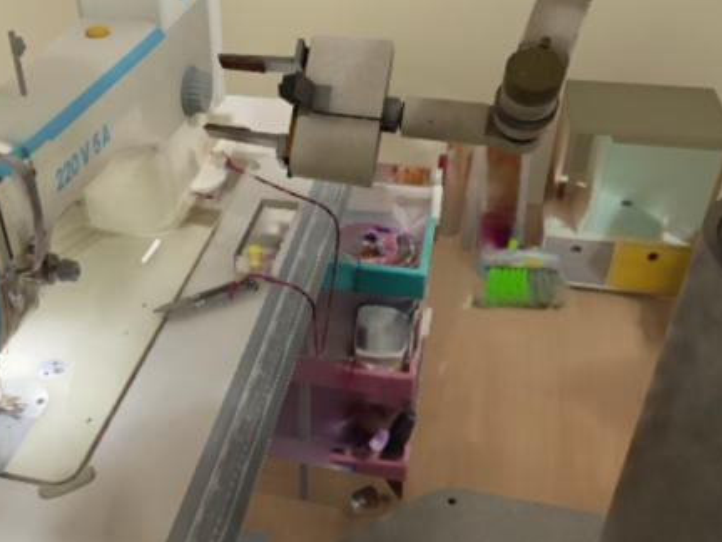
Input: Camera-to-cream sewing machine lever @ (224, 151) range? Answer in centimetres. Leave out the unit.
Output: 87.2
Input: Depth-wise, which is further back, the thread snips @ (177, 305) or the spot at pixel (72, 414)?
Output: thread snips @ (177, 305)
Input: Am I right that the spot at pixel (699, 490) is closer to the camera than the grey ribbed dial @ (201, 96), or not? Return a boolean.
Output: True
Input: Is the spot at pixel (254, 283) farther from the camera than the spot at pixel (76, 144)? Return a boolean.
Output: True
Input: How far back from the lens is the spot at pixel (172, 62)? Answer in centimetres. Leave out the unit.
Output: 77.9
